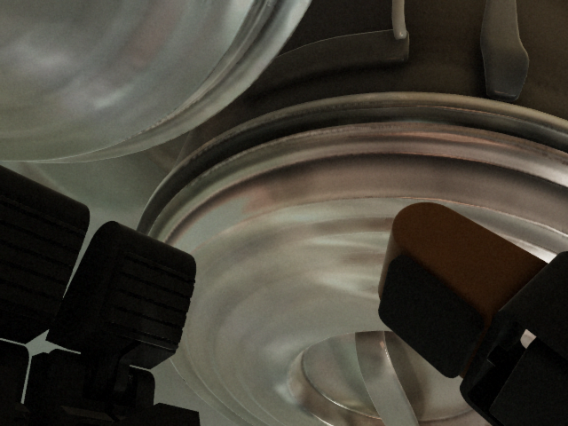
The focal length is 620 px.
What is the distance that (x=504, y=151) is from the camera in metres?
0.305

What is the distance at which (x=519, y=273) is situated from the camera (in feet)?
0.385

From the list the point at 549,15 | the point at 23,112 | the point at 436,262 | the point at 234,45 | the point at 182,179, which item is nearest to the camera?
the point at 436,262

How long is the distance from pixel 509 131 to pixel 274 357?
8.06 inches

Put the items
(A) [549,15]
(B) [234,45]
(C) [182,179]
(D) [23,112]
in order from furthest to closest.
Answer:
1. (A) [549,15]
2. (C) [182,179]
3. (D) [23,112]
4. (B) [234,45]

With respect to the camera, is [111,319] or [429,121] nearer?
[111,319]

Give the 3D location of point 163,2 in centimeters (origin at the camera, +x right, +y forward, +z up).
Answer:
(-4.9, 25.6, 8.7)

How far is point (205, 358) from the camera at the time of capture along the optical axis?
44.5 cm

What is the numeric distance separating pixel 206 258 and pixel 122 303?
0.239 m

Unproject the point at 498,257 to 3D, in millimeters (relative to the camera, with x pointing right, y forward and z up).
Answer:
(41, 120, -9)

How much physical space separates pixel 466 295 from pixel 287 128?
230 millimetres

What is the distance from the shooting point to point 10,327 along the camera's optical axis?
12.5cm

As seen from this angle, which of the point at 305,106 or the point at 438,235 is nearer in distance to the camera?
the point at 438,235

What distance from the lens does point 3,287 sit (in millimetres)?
118

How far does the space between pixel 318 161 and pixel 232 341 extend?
0.493ft

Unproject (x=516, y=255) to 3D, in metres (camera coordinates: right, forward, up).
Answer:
(0.045, 0.120, -0.008)

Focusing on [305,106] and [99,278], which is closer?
[99,278]

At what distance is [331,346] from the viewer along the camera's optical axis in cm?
41.6

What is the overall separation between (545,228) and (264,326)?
0.571ft

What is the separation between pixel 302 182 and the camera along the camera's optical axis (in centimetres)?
32.8

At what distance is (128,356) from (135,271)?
0.070ft

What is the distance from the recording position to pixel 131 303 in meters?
0.135

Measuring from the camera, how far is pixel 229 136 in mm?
349
